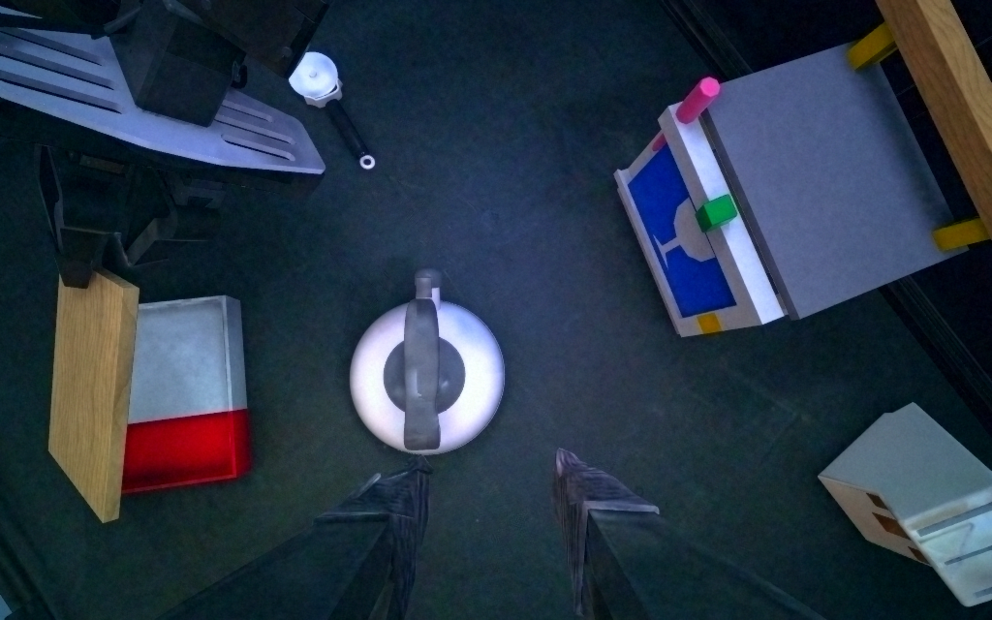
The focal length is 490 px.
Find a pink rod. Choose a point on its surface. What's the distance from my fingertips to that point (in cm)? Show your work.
Where the fingertips would meet: pixel (493, 463), depth ≈ 11.2 cm
Pink rod: pixel (685, 111), depth ≈ 29.8 cm
Ahead = object depth - fingertip depth = 29.8 - 11.2 = 18.6 cm
Right of the fingertips ≈ 11.6 cm
Down from the fingertips ≈ -15.5 cm
Distance = √(ahead² + right² + down²) = √(18.6² + 11.6² + (-15.5)²) = 26.8 cm
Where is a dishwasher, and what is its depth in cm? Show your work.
Pixel: (811, 149)
Edges: (746, 75), (840, 303)
Size in pixels = √((840 - 746)² + (303 - 75)²) = 247 px
Actual size ≈ 15.2 cm
Depth = focal length × actual size / size in pixels = 490 × 15.2 / 247 = 30.2 cm
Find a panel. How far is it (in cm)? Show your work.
Pixel: (91, 437)
Edges: (85, 498), (100, 265)
Size in pixels = √((100 - 85)² + (498 - 265)²) = 233 px
Actual size ≈ 12.7 cm
Depth = focal length × actual size / size in pixels = 490 × 12.7 / 233 = 26.7 cm
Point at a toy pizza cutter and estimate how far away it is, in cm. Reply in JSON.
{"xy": [312, 77], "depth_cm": 42.9}
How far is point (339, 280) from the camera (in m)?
0.42
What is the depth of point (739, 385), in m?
0.44
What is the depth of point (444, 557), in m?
0.40
